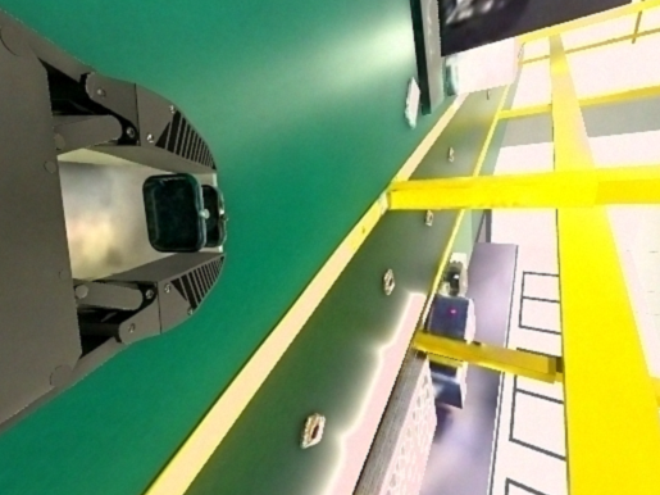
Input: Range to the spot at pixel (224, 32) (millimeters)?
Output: 252 mm
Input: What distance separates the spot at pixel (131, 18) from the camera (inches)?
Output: 7.7 in
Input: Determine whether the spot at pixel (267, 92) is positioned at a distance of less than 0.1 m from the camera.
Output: no
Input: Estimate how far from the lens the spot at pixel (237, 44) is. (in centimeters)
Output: 26.3 cm
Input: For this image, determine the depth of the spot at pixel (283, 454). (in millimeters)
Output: 355 mm
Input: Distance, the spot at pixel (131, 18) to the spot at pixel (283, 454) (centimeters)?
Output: 44.4 cm
